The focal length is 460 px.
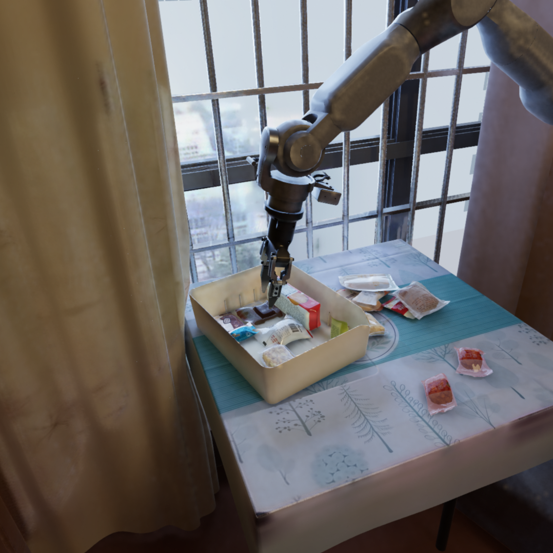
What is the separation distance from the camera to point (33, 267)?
2.905ft

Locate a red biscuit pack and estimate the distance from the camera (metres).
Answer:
(295, 303), 0.981 metres

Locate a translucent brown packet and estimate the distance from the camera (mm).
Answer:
(253, 313), 1034 mm

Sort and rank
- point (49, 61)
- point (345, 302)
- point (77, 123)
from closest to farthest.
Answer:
1. point (49, 61)
2. point (77, 123)
3. point (345, 302)

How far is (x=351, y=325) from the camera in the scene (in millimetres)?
934

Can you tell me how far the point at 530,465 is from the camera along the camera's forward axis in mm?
827

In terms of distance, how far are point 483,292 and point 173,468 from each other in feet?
3.407

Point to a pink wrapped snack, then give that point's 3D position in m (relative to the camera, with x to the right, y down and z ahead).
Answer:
(474, 357), at (0.369, 0.150, 0.859)

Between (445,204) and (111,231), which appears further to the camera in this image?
(445,204)

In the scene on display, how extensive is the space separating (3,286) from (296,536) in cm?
68.8

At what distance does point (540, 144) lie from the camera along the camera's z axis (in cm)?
116.3

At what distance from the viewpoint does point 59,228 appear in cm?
84.1

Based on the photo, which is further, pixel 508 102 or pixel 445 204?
pixel 445 204

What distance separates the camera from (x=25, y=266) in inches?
34.80

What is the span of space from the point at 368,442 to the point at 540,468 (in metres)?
0.686

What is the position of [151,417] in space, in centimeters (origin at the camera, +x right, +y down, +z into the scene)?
(-29.5, 33.4, 109.9)

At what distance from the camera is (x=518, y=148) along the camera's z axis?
1.200m

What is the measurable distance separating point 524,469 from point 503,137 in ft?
2.722

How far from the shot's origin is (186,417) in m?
1.142

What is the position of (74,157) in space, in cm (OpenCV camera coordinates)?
(-35.3, -20.9, 79.9)
